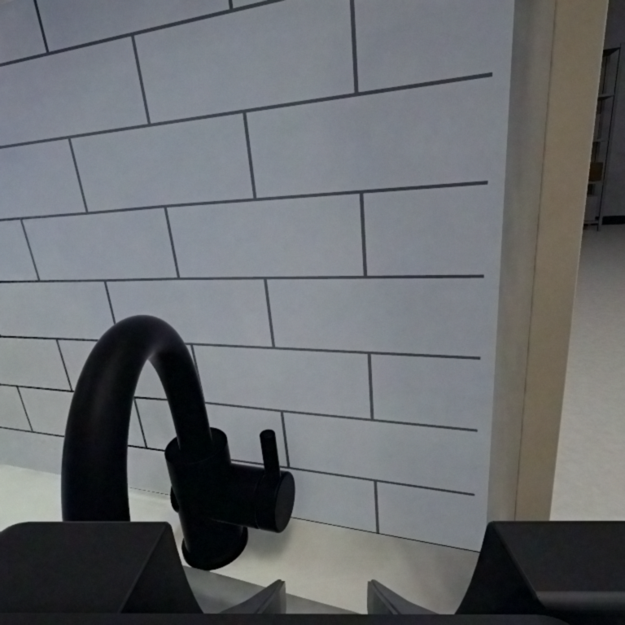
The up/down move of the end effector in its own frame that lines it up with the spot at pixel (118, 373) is 0.07 m up.
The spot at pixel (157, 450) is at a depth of 0.27 m.
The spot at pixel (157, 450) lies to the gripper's left.
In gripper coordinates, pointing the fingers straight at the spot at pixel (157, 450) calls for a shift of 0.11 m left and 0.03 m down.
